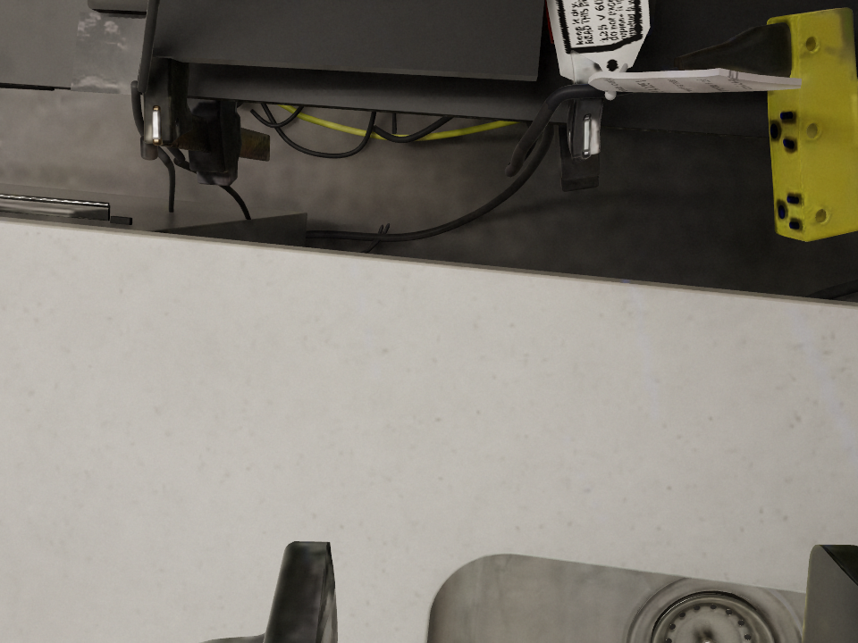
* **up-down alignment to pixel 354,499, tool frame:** 13.2 centimetres down
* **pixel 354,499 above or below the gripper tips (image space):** above
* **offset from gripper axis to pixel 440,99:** 0.6 centimetres to the right / 8.2 centimetres up
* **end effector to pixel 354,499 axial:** 37.5 centimetres
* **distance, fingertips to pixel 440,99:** 41.7 centimetres
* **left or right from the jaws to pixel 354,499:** left
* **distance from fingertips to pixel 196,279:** 41.4 centimetres
